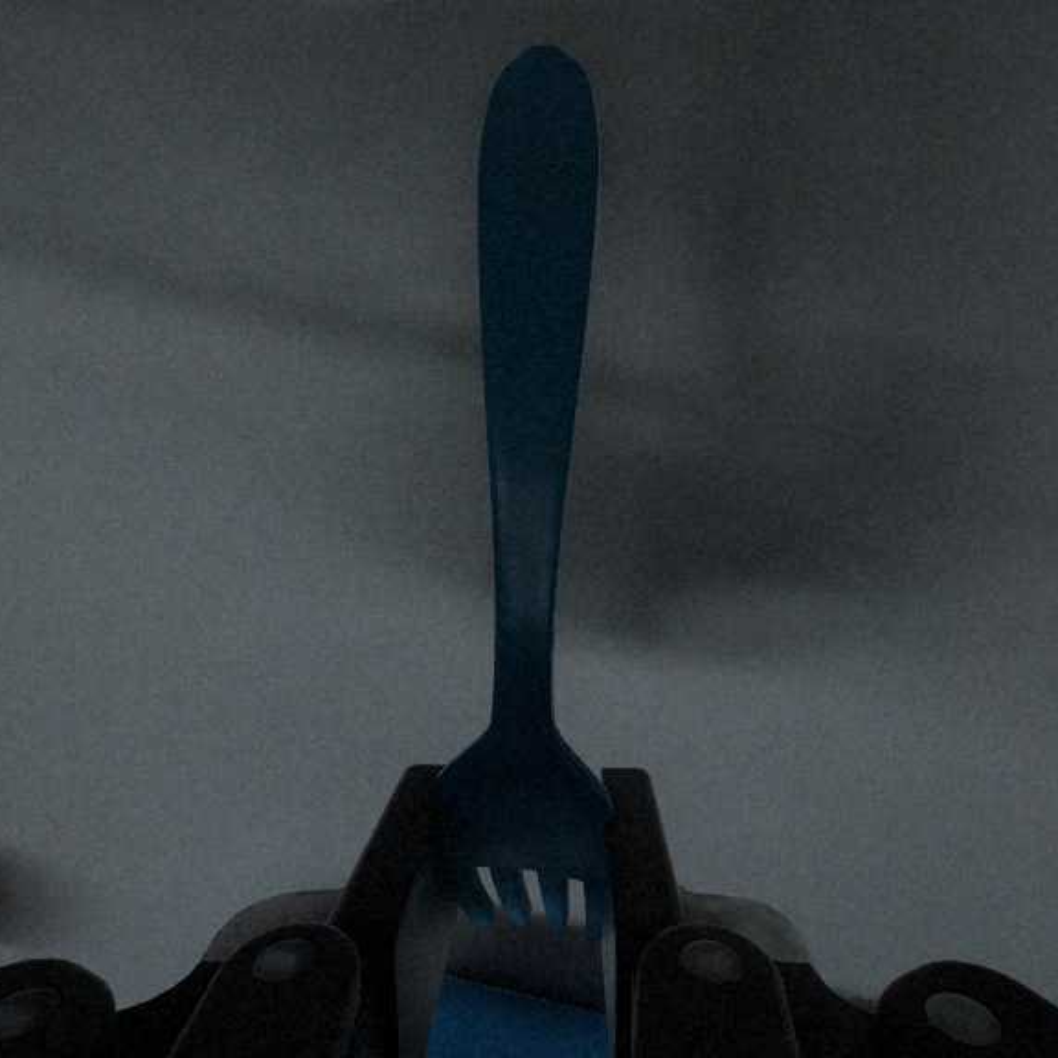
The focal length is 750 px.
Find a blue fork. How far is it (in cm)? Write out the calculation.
Pixel: (544, 821)
Endpoints: (521, 53), (521, 925)
Apparent size = 925 - 53 = 872 px
Physical size ≈ 10.3 cm
Depth = focal length · physical size / apparent size = 750 · 10.3 / 872 = 8.9 cm
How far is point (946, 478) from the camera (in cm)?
14.4
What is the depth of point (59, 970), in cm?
6.1
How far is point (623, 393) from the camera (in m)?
0.14
